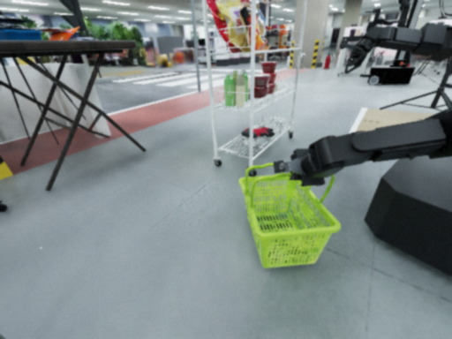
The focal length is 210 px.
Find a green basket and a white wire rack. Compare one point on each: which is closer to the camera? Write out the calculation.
Green basket: pixel (297, 240), depth: about 61.4 cm
White wire rack: pixel (207, 34), depth: about 98.4 cm
Depths: 61.4 < 98.4
Closer to the camera: green basket
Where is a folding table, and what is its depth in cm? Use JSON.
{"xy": [67, 47], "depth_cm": 99.6}
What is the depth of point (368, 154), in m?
0.420
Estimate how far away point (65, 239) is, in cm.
86.1
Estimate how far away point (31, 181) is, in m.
1.275
